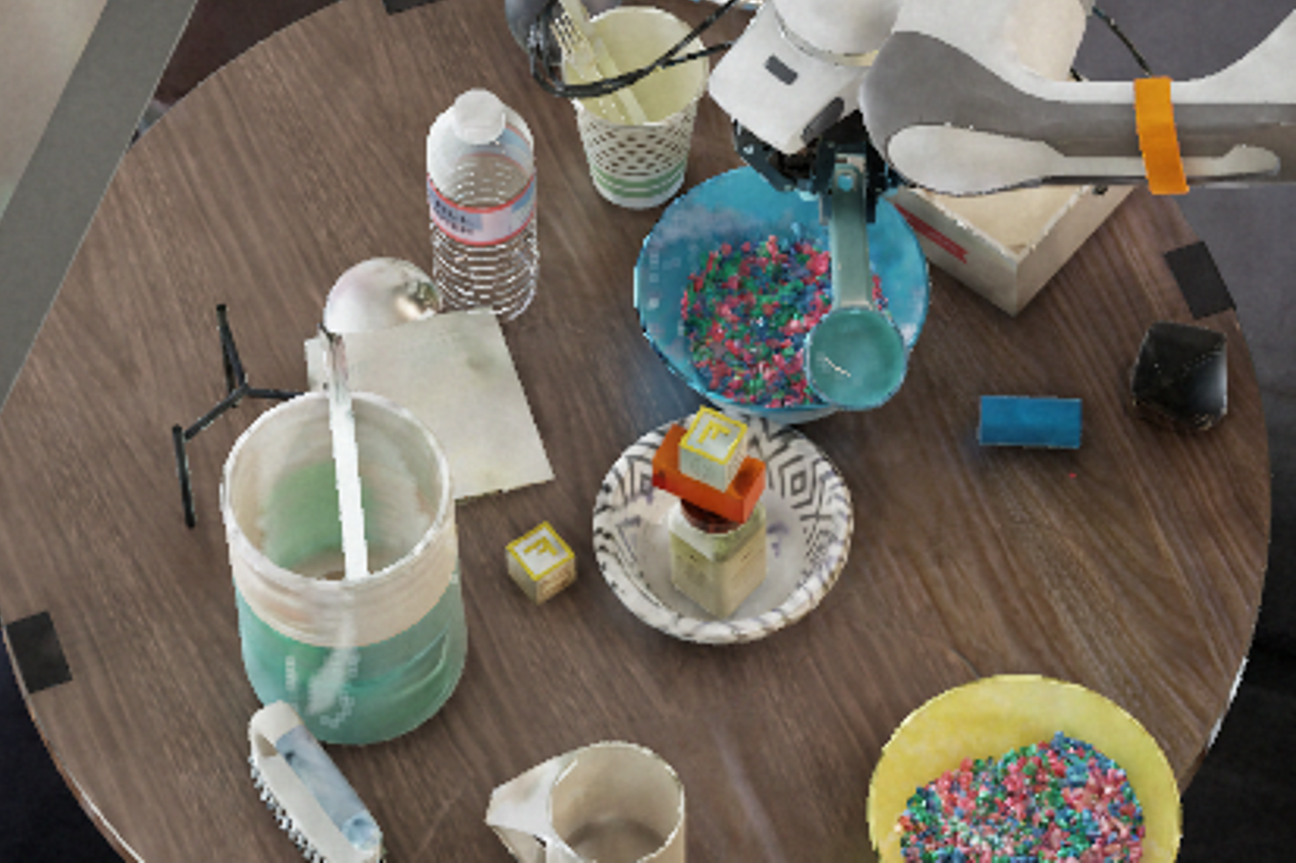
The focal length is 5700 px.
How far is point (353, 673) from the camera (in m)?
3.239
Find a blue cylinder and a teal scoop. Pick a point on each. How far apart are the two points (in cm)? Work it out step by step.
Blue cylinder: pixel (1062, 425), depth ≈ 338.8 cm
Teal scoop: pixel (870, 365), depth ≈ 333.4 cm
Offset in the image plane ≈ 12.3 cm
Depth offset = 338.8 - 333.4 = 5.4 cm
Distance = √(offset in the image plane² + depth offset²) = √(12.3² + 5.4²) = 13.4 cm
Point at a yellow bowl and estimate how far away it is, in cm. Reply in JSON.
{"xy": [961, 710], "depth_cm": 326.0}
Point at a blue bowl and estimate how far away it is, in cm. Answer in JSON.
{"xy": [654, 284], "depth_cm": 341.9}
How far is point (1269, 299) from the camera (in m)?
4.234
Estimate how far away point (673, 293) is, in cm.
344.0
